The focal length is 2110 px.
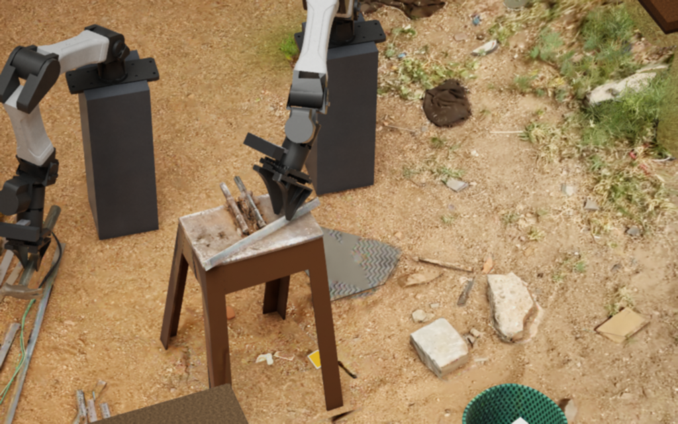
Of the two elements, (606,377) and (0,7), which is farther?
(0,7)

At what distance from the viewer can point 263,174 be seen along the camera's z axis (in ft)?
13.96

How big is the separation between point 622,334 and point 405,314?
1.587 feet

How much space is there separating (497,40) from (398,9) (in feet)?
0.94

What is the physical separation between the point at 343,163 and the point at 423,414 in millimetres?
703

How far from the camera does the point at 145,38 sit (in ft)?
17.66

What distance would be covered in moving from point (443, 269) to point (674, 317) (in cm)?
53.1

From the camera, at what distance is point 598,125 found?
506.2 centimetres

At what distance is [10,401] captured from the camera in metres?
4.52

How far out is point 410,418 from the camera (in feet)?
14.79

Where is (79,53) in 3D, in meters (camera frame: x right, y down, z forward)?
(-0.545, -0.331, 4.425)

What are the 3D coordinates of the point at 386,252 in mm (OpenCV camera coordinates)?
(109, 93, 4844)

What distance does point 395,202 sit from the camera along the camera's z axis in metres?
4.96

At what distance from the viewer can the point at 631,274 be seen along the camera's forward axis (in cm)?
477.5

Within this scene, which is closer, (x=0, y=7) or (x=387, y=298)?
(x=387, y=298)

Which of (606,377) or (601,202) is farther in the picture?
(601,202)

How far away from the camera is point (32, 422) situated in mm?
4490

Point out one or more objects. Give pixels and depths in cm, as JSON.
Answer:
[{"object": "rough concrete chunk", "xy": [510, 291], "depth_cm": 471.6}, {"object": "metal stool", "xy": [230, 228], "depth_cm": 429.7}, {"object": "grey concrete block", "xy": [452, 347], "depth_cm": 460.5}, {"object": "grey metal strip", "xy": [253, 236], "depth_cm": 426.0}, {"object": "long steel strip", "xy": [48, 284], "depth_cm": 477.4}, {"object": "dark brown rag", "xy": [451, 99], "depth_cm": 516.3}]
